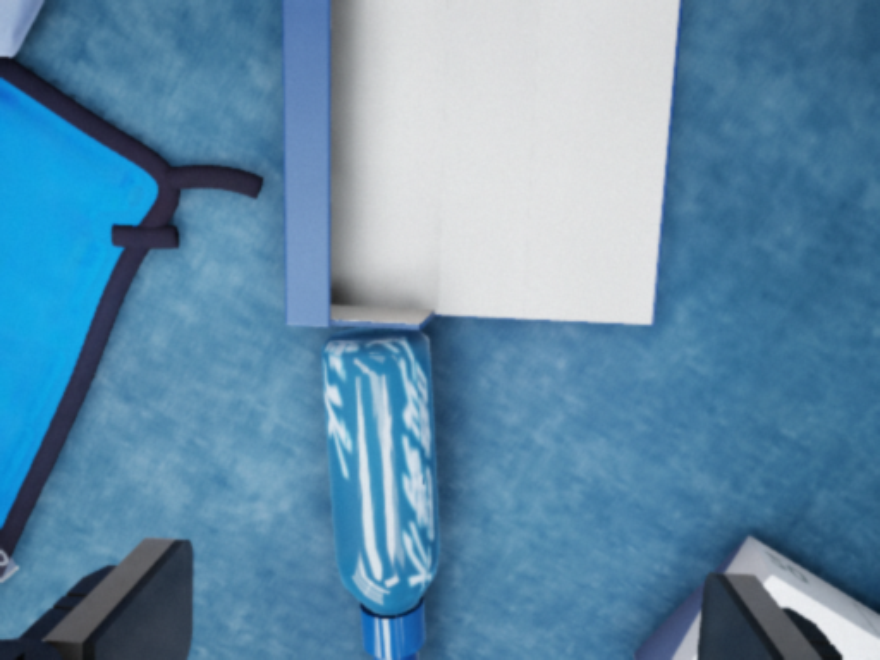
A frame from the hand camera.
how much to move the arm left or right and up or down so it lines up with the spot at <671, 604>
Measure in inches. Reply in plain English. Move the gripper 3.6 inches to the right and 3.9 inches down.
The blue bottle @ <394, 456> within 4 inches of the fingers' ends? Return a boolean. False
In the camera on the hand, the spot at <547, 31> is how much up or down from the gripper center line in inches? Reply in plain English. Go 5.2 inches up.
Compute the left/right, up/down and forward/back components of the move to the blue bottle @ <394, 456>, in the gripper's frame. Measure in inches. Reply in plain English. Using the gripper's own axes, the move from the fingertips to the blue bottle @ <394, 456> is 0.9 inches to the left, 0.9 inches down and 6.4 inches forward.
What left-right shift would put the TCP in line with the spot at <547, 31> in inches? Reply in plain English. About 1.3 inches to the right.
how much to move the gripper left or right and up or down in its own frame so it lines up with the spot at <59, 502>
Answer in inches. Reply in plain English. The sideways and vertical offset from the gripper's axis to the spot at <59, 502> is 7.0 inches to the left and 2.4 inches down.
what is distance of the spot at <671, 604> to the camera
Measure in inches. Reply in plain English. Somewhere near 14.1 inches.
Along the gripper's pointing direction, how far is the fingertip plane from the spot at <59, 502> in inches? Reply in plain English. About 8.5 inches along the axis.
